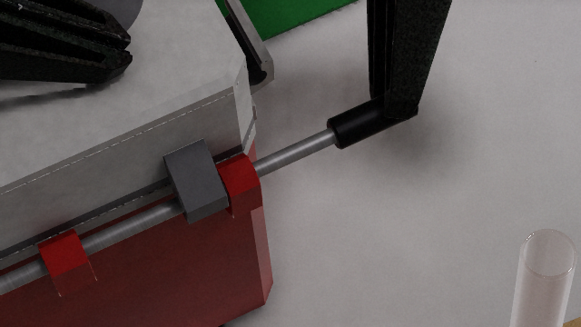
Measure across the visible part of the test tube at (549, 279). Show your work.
Real size: about 1.7 cm
Edge pixels: (516, 275), (571, 283)
Size in pixels = sqrt((571 - 516)^2 + (283 - 275)^2) = 56 px
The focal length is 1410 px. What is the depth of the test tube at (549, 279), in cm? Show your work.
Distance = focal length * real size / size in pixels = 1410 * 1.7 / 56 = 42.8 cm
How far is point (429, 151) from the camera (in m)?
0.669
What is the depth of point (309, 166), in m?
0.668
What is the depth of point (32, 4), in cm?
44.0
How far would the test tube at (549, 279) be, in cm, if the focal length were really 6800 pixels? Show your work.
Distance = focal length * real size / size in pixels = 6800 * 1.7 / 56 = 206.4 cm
